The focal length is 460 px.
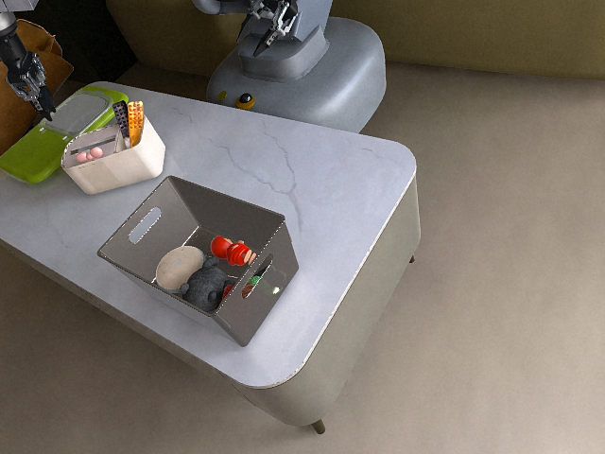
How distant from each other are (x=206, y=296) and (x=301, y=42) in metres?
0.916

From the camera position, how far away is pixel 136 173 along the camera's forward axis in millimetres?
1086

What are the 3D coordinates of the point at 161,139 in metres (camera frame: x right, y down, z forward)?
(-0.372, -0.230, 1.197)

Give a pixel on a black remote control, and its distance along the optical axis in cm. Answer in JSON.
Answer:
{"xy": [120, 117], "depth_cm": 109.6}

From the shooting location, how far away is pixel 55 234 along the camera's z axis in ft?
3.511

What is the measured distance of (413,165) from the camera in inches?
36.17

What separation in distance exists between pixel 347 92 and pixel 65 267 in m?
0.888

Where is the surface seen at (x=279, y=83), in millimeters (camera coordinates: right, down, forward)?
(-71, -440, 1399)

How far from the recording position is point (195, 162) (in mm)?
1102

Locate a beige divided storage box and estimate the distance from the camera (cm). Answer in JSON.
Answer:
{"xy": [104, 176], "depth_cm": 108.1}

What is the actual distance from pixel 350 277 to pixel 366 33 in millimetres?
991

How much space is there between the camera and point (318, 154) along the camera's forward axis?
3.310ft

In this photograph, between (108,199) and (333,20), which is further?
(333,20)

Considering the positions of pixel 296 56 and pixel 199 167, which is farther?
pixel 296 56

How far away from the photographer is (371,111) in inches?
58.66

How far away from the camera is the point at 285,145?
1056 millimetres

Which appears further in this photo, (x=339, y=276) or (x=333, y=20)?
(x=333, y=20)

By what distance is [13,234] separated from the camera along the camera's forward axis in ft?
3.642

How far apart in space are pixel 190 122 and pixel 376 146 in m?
0.524
